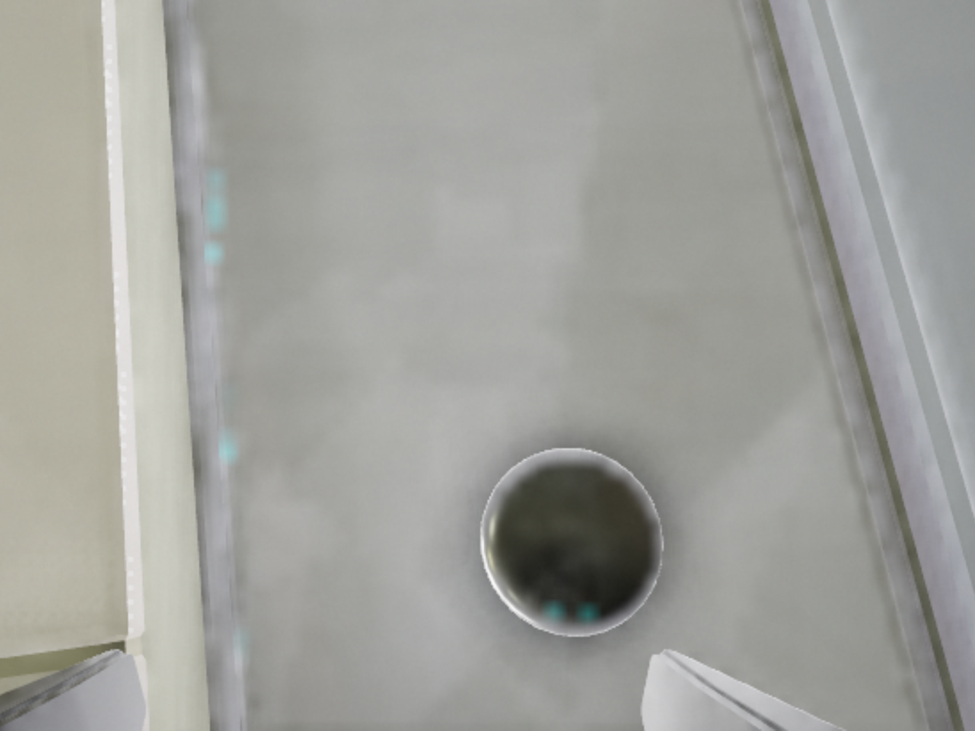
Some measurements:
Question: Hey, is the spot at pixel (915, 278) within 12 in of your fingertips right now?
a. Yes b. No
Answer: a

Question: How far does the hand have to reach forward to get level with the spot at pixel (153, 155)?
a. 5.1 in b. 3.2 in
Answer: a

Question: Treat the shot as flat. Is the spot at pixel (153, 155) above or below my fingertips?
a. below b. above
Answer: b

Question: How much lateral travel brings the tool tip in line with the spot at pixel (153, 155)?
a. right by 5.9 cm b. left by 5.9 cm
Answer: b

